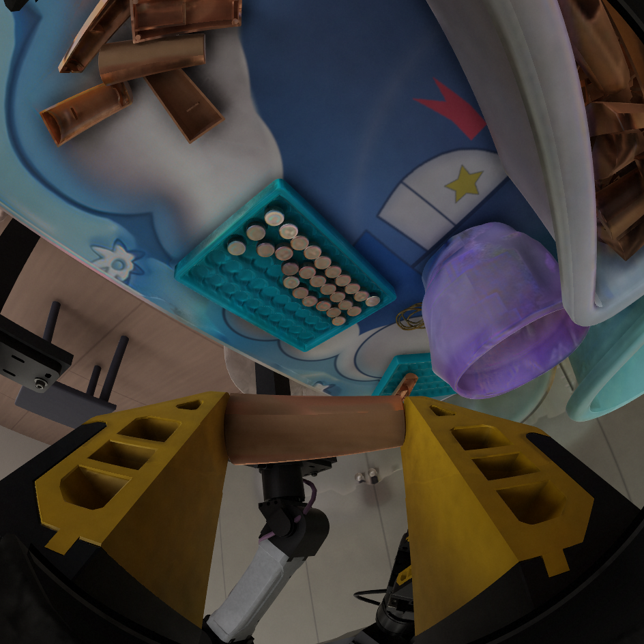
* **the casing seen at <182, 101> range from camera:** 141 millimetres.
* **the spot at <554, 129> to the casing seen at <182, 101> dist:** 156 millimetres.
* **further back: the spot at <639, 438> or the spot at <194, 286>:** The spot at <639, 438>.
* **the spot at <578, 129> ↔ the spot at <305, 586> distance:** 1409 millimetres.
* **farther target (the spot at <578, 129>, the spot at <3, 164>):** The spot at <3, 164>.
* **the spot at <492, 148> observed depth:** 188 millimetres.
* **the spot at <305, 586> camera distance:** 1061 millimetres.
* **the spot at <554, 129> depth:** 71 millimetres.
